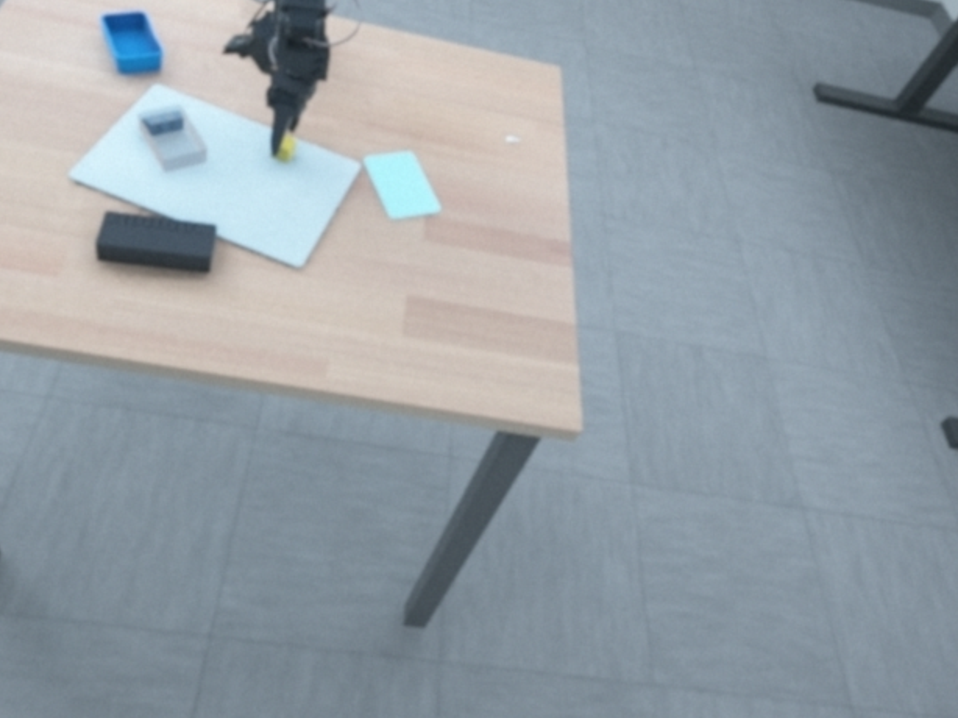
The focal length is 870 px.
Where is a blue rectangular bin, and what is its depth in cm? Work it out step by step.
Location: (133, 36)
Endpoints: (109, 51), (154, 33)
Size in pixels = sqrt((154 - 109)^2 + (51 - 33)^2) = 48 px
True size ≈ 6.8 cm
Distance from the camera = focal length * true size / size in pixels = 870 * 6.8 / 48 = 123.2 cm
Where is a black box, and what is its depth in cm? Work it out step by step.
Location: (183, 252)
Endpoints: (96, 234), (215, 248)
Size in pixels = sqrt((215 - 96)^2 + (248 - 234)^2) = 120 px
True size ≈ 12.4 cm
Distance from the camera = focal length * true size / size in pixels = 870 * 12.4 / 120 = 89.9 cm
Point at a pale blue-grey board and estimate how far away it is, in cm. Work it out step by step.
Location: (242, 189)
Endpoints: (110, 129), (330, 216)
Size in pixels = sqrt((330 - 110)^2 + (216 - 129)^2) = 237 px
True size ≈ 29.4 cm
Distance from the camera = focal length * true size / size in pixels = 870 * 29.4 / 237 = 107.9 cm
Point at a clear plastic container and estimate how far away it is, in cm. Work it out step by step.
Location: (189, 156)
Endpoints: (150, 150), (194, 125)
Size in pixels = sqrt((194 - 150)^2 + (150 - 125)^2) = 51 px
True size ≈ 6.2 cm
Distance from the camera = focal length * true size / size in pixels = 870 * 6.2 / 51 = 105.8 cm
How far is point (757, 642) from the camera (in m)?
1.634
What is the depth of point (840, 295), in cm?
232.6
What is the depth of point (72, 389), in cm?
164.4
